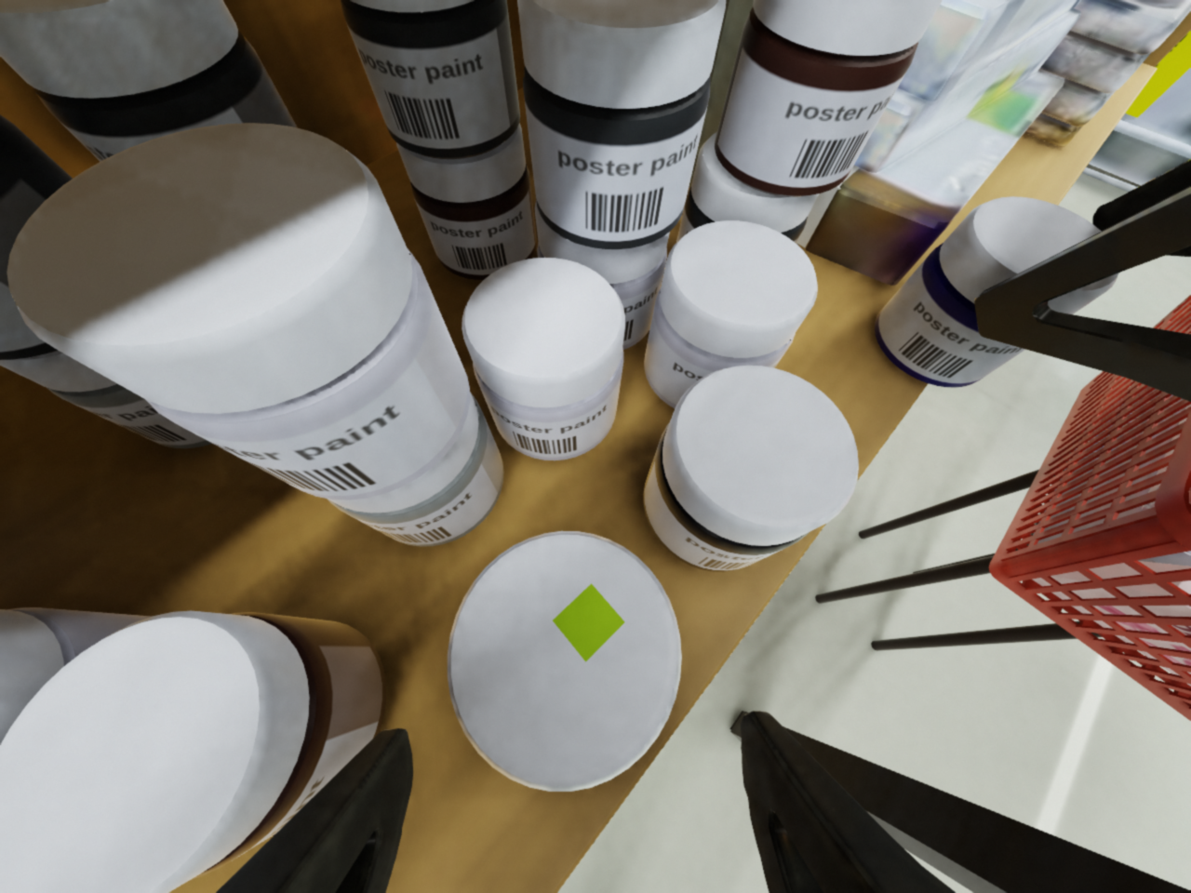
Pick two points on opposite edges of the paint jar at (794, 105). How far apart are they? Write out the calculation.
Actual size ≈ 4.5 cm
Opposite edges: (727, 89), (875, 125)
Size in pixels = √((875 − 727)² + (125 − 89)²) = 152 px
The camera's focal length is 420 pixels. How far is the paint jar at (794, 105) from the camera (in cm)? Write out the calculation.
Depth = focal length × actual size / size in pixels = 420 × 4.5 / 152 = 12.4 cm
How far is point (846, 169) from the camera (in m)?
0.137
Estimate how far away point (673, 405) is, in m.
0.162
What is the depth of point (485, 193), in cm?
15.7
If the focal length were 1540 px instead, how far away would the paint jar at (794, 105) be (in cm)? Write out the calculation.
Depth = focal length × actual size / size in pixels = 1540 × 4.5 / 152 = 45.6 cm
